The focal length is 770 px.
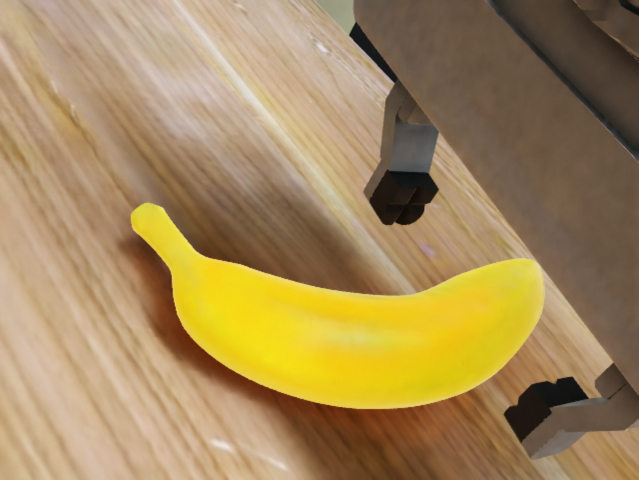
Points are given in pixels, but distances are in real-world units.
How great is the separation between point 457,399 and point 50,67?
21.0cm

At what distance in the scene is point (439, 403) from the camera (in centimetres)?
27.4

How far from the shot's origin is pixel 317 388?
23.1 cm

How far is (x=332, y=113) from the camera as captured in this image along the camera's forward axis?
0.389 metres

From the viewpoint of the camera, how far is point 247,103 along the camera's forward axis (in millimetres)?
362

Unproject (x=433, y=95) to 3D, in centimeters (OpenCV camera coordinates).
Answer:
(3.4, -4.3, 22.8)

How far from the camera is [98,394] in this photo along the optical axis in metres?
0.219

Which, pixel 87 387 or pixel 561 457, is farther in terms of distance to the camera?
pixel 561 457

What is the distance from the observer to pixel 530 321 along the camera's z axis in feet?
0.950

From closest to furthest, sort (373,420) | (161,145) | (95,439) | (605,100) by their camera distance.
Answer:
1. (605,100)
2. (95,439)
3. (373,420)
4. (161,145)

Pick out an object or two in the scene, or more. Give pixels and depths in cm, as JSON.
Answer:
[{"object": "yellow banana", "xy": [441, 326], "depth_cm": 24.9}]

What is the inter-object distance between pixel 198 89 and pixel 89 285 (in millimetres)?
137

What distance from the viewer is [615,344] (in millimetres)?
180

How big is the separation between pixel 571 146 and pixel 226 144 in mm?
176

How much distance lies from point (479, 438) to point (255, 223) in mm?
116

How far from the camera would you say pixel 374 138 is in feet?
1.277

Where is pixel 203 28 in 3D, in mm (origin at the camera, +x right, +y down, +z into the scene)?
(-60, -108, 395)

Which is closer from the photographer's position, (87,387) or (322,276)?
(87,387)
